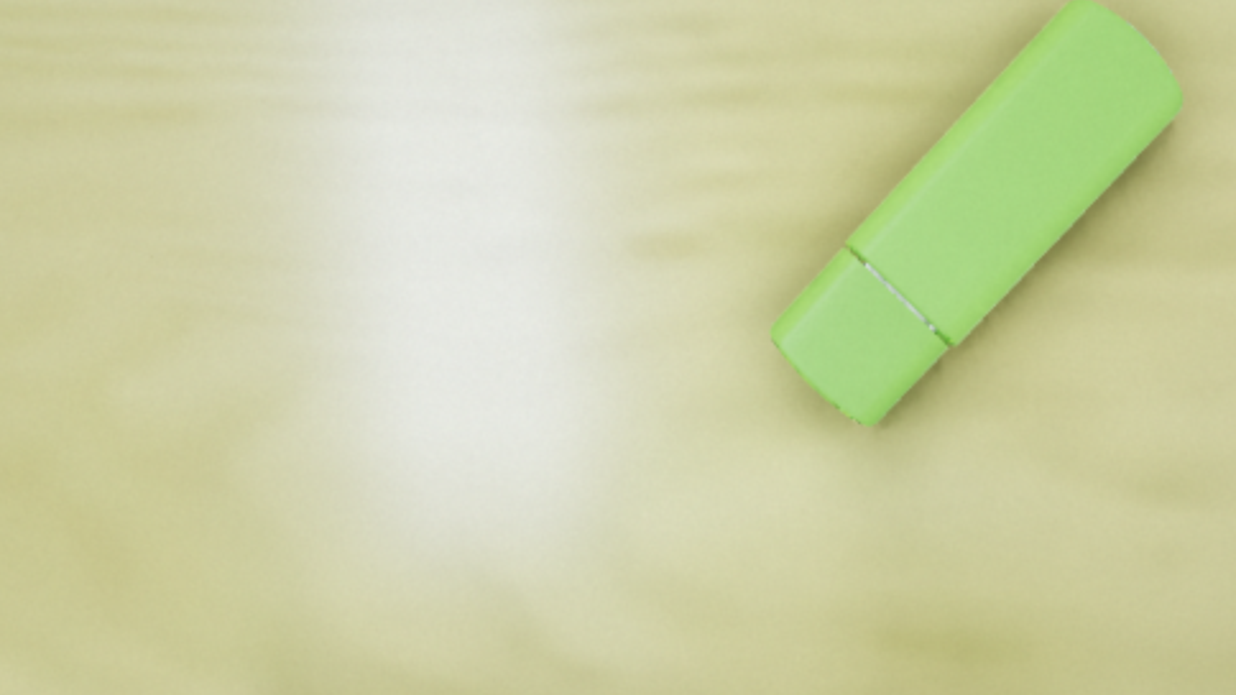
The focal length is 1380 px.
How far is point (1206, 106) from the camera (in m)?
0.169
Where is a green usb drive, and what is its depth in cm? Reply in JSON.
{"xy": [969, 223], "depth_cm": 16.2}
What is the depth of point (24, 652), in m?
0.182
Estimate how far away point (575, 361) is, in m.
0.175
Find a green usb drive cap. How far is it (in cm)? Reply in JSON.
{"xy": [859, 336], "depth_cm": 16.6}
